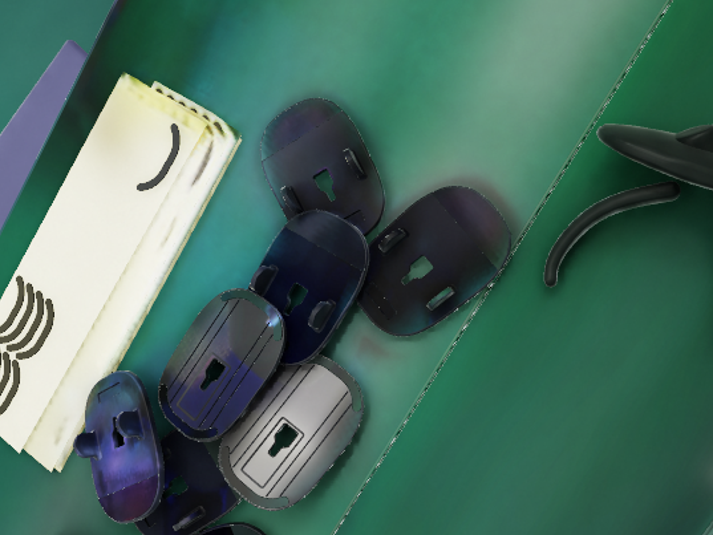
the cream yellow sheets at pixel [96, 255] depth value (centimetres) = 57.4
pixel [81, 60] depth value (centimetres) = 92.7
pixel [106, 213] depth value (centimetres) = 57.5
